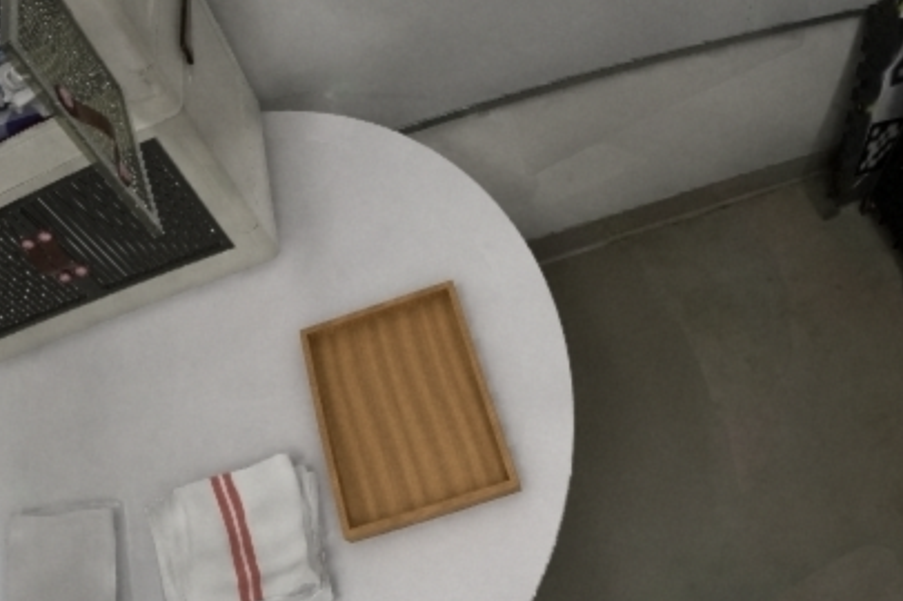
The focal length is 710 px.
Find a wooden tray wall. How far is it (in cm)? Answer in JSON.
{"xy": [408, 517], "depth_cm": 65.9}
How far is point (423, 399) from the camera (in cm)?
73.4
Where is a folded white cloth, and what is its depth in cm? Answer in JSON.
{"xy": [74, 564], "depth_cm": 67.8}
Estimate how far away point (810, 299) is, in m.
1.547
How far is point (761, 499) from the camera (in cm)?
134.7
